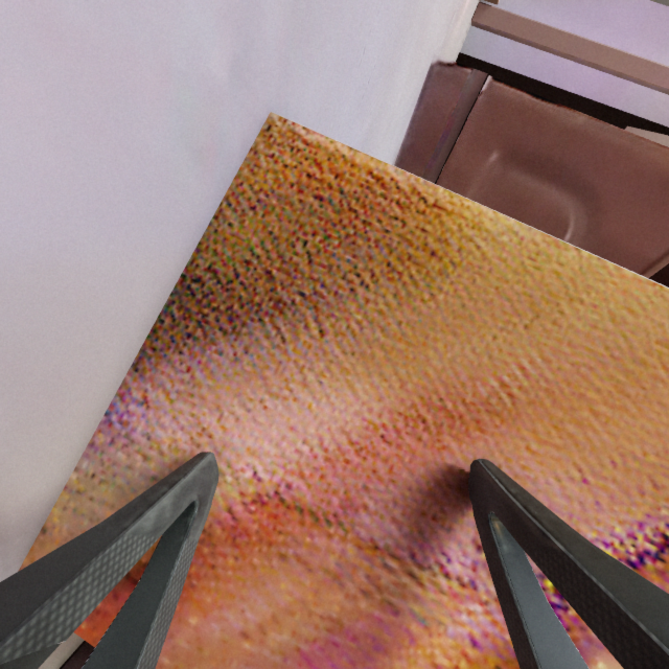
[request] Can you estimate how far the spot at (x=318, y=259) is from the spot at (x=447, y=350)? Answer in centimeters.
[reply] roughly 6.3 cm
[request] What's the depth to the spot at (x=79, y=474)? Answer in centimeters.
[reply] roughly 10.2 cm
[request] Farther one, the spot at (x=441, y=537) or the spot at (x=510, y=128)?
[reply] the spot at (x=510, y=128)
